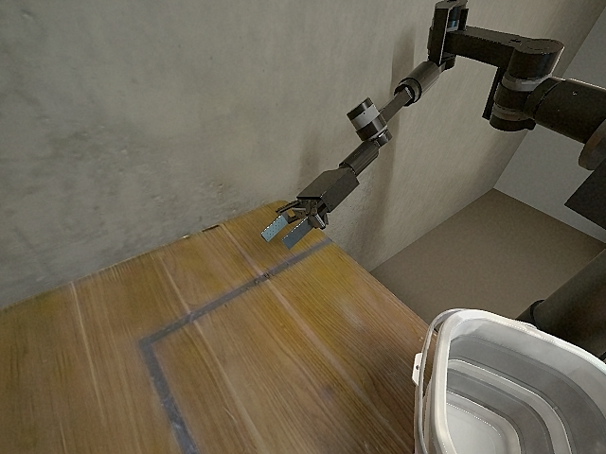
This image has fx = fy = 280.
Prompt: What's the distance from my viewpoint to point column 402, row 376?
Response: 52 cm or so.

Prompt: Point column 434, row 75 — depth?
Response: 72 cm from the camera.

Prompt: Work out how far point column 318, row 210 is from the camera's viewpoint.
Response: Its depth is about 54 cm.

